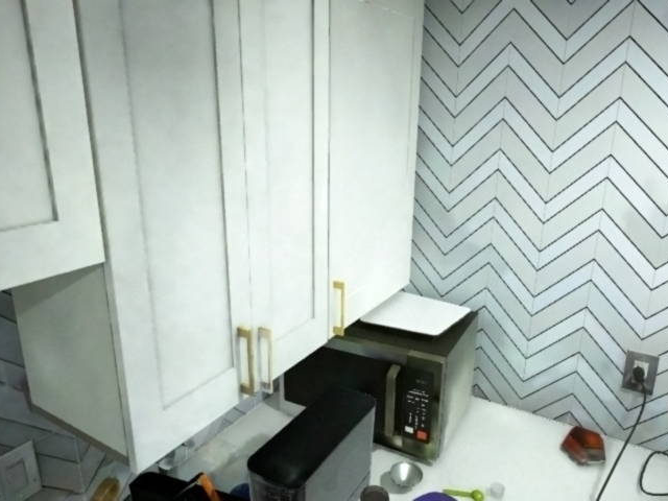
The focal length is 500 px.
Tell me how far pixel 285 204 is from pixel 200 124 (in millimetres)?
288

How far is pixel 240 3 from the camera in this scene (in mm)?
885

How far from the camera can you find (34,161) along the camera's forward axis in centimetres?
64.2

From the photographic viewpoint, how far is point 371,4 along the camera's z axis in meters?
1.268

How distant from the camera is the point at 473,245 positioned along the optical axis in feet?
5.313

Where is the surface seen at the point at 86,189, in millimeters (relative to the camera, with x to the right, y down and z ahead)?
(-342, -84, 698)

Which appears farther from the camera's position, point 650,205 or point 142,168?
point 650,205

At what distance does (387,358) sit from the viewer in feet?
4.587

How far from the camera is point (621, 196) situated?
4.463 feet

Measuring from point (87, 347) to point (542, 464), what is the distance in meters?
1.235

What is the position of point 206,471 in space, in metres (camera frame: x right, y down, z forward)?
(-0.352, 0.609, 1.390)

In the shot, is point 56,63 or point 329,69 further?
point 329,69

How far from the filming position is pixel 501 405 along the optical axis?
66.77 inches

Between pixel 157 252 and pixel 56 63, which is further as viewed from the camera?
pixel 157 252

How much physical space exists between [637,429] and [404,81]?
1.242 m

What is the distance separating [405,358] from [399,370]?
36 millimetres

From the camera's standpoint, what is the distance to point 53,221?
66.9 cm
